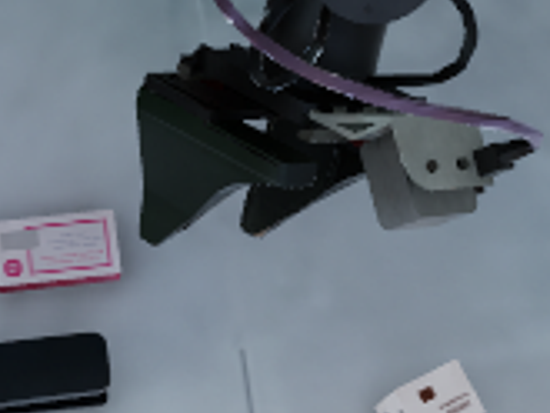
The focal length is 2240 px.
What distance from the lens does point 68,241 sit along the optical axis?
3.904 ft

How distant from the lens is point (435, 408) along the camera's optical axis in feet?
3.768

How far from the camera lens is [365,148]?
987mm

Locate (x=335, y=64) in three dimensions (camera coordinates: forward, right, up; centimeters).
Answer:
(102.0, 2.7, 6.4)

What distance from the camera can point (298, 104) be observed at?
100.5 centimetres

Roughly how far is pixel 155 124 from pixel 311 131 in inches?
3.34

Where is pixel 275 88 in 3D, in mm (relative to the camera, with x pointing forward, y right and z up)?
(984, 0, 52)

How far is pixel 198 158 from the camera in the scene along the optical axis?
1.029 m

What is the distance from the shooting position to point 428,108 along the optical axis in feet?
2.999

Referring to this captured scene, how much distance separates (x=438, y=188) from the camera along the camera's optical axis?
976mm

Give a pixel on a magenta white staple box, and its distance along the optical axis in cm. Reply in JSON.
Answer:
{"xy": [81, 258], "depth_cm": 118.9}

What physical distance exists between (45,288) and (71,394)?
80mm

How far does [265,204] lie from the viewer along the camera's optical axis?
112.2 cm
